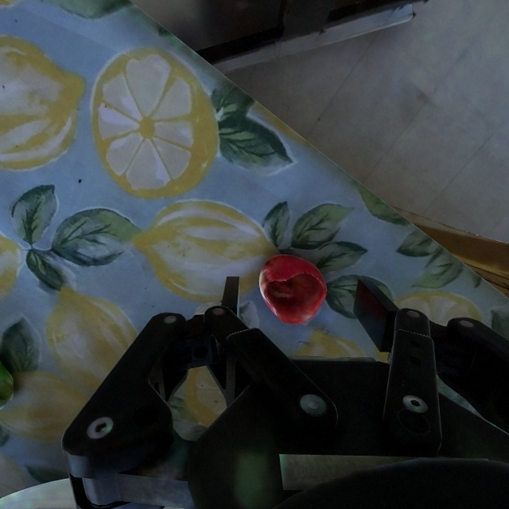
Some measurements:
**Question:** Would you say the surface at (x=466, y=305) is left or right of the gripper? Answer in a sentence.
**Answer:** With respect to the fingers, the surface at (x=466, y=305) is located on the right.

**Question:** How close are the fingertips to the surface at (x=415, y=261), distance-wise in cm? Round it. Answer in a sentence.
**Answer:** Measured from the fingertips, the surface at (x=415, y=261) is 9 cm away.

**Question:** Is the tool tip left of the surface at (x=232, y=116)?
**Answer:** No.

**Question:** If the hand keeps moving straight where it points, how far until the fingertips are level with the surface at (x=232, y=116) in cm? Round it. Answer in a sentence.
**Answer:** The forward offset of the surface at (x=232, y=116) from the gripper's fingertips along the tool axis is 3 cm.

